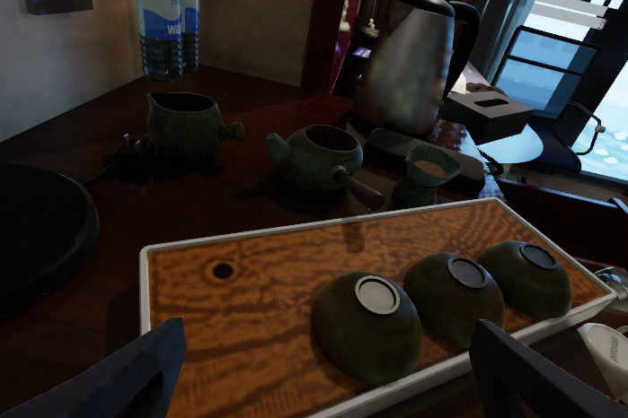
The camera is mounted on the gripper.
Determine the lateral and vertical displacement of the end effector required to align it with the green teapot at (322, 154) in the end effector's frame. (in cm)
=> To line the gripper up with the green teapot at (322, 154) in its own frame, it should move 1.1 centimeters to the left and 2.9 centimeters down.
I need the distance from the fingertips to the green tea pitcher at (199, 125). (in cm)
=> Around 32.9 centimeters to the green tea pitcher at (199, 125).
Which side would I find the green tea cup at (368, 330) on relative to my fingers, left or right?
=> Right for the green tea cup at (368, 330).
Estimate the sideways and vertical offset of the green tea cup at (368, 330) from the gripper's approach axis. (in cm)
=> The alignment correction needed for the green tea cup at (368, 330) in the gripper frame is 2.3 centimeters to the right and 7.7 centimeters down.
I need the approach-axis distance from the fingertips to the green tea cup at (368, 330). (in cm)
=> About 8.0 centimeters, forward only.
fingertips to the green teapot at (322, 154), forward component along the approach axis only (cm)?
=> The green teapot at (322, 154): 28.2 centimeters.
